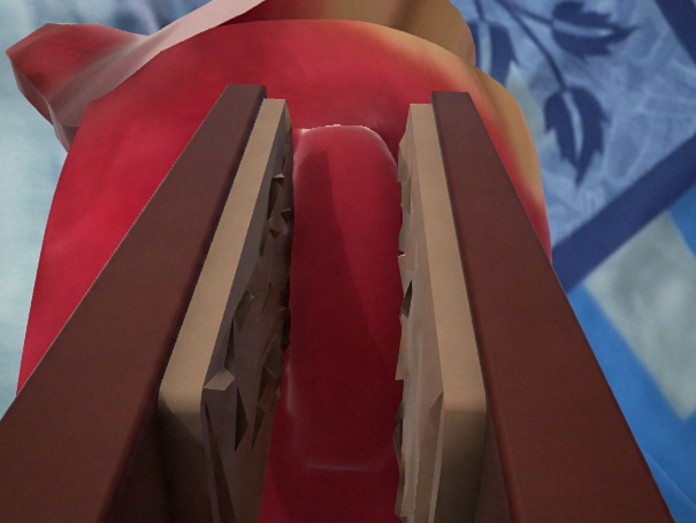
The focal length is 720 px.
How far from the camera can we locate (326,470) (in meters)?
0.066

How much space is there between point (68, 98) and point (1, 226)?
8.6 centimetres

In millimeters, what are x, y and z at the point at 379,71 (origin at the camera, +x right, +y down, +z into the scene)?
(4, -24, 92)

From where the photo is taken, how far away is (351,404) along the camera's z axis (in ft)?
0.194

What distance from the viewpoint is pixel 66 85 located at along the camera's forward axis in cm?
14.3

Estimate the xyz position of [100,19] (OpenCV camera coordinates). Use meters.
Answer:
(-0.072, -0.071, 0.211)

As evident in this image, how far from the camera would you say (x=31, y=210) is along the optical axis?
0.207 meters

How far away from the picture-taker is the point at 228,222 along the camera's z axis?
46 millimetres

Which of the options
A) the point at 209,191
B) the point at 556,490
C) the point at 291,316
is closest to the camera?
the point at 556,490

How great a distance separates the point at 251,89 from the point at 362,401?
0.096ft

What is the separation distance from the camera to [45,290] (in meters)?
0.094

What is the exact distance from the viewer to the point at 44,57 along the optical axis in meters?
0.157

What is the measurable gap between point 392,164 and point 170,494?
0.041m

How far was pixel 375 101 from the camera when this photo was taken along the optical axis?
0.279 ft

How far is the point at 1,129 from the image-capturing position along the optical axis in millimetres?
209

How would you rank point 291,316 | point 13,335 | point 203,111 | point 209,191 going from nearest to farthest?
point 209,191 < point 291,316 < point 203,111 < point 13,335

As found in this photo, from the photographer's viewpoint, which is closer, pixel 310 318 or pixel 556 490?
pixel 556 490

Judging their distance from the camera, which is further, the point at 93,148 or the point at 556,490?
the point at 93,148

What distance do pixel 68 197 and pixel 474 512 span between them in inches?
3.02

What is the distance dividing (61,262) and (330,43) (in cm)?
4.5

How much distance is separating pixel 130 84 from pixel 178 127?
18 millimetres

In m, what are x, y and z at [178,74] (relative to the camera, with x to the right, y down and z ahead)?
(-0.023, -0.025, 0.097)

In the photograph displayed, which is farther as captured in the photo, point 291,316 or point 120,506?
point 291,316
